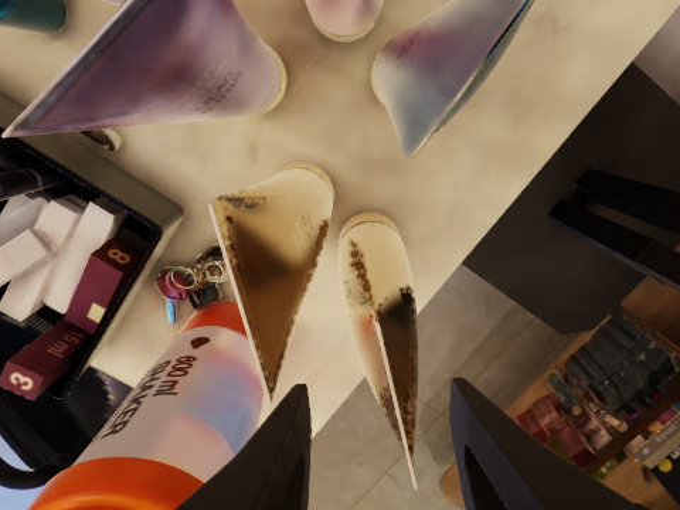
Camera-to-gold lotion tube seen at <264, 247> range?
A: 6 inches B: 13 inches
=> A
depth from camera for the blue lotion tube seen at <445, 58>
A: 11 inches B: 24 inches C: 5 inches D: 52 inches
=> C
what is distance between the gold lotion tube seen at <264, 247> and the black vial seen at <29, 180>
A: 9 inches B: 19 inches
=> A
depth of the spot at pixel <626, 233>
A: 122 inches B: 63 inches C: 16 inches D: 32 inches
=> D
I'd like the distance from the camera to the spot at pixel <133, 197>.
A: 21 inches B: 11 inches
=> B
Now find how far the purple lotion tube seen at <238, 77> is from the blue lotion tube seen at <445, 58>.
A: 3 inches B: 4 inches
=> B
